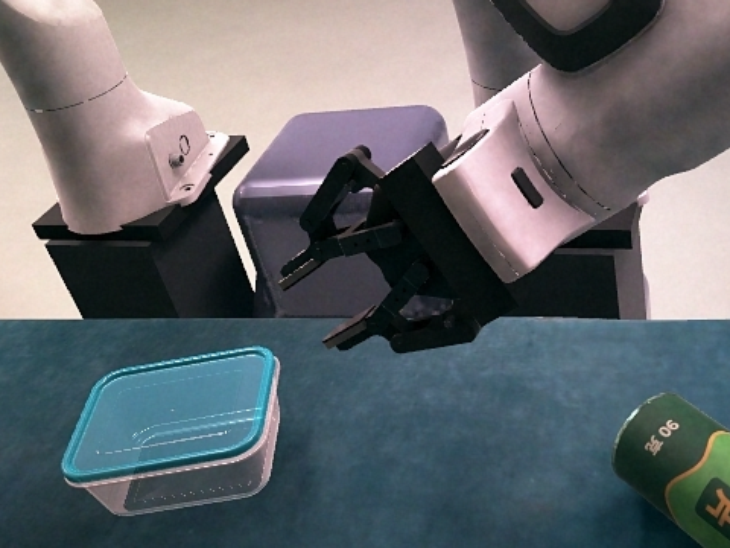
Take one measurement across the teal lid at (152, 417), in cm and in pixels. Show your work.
True size ≈ 14.2 cm
Endpoints: (74, 431), (269, 397)
Size in the image = √((269 - 74)² + (431 - 397)²) = 198 px
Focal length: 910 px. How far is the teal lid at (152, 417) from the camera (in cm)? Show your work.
Depth = focal length × true size / size in the image = 910 × 14.2 / 198 = 65.3 cm
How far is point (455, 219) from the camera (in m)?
0.442
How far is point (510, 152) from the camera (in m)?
0.444
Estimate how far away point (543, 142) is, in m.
0.448
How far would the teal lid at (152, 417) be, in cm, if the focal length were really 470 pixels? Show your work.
Depth = focal length × true size / size in the image = 470 × 14.2 / 198 = 33.7 cm
